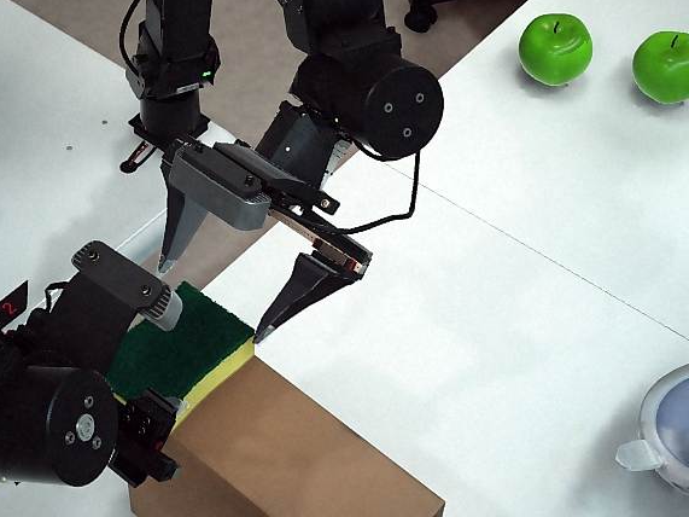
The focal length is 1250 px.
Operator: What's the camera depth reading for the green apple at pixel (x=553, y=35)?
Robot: 4.5 feet
